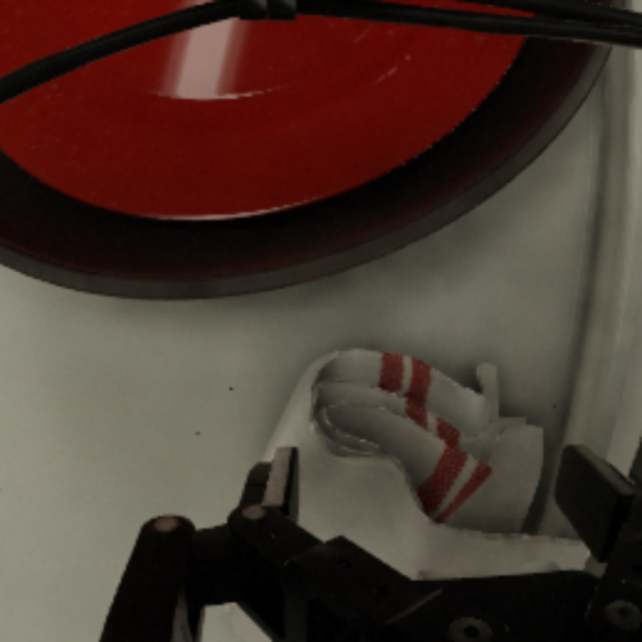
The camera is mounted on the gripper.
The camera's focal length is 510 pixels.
(1) Please state the horizontal and vertical adjustment that aligns the gripper's axis with pixel (x=122, y=13). (in inches) No need to be exact.
Solution: Left: 5in, then up: 7in.
(2) Which is nearer the gripper, pixel (x=495, y=324) or pixel (x=85, y=430)?
Solution: Pixel (x=495, y=324).
(3) tcp to pixel (x=122, y=13) along the approach axis, how far
(in inches) No need to be exact.
Solution: 2in.
